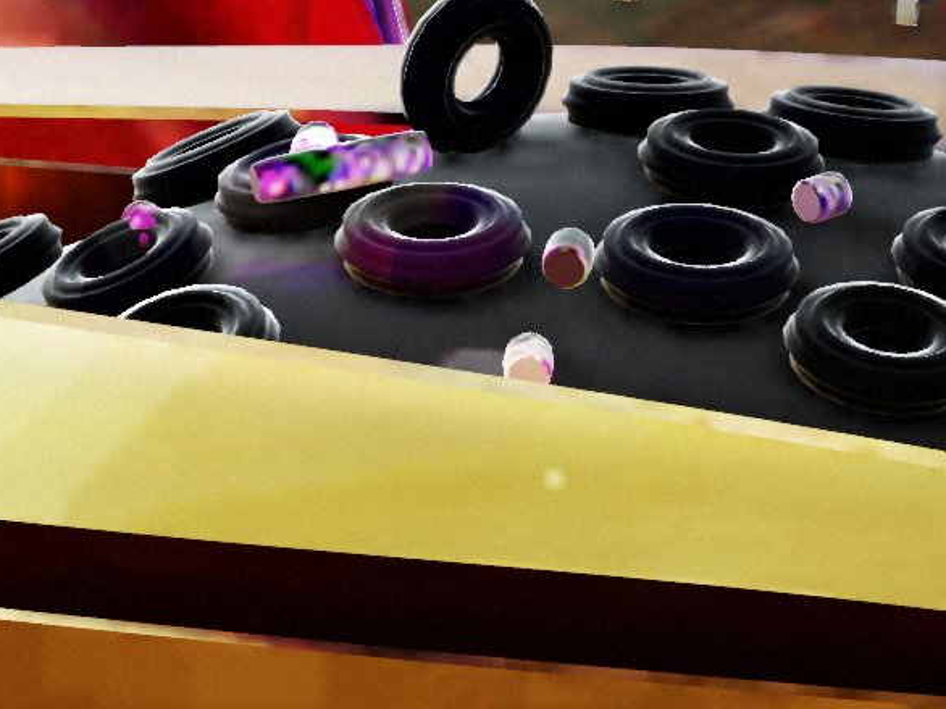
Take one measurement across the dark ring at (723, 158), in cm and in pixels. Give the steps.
True size ≈ 5.1 cm
Edge pixels: (639, 158), (821, 158)
Size in pixels = 821 − 639 = 182 px
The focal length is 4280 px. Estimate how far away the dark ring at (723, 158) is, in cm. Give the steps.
Distance from the camera = focal length × true size / size in pixels = 4280 × 5.1 / 182 = 119.9 cm
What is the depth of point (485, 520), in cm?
103.3
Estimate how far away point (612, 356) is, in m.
1.104
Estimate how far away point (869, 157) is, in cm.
121.4
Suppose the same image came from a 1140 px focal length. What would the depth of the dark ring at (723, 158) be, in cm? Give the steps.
Distance from the camera = focal length × true size / size in pixels = 1140 × 5.1 / 182 = 31.9 cm
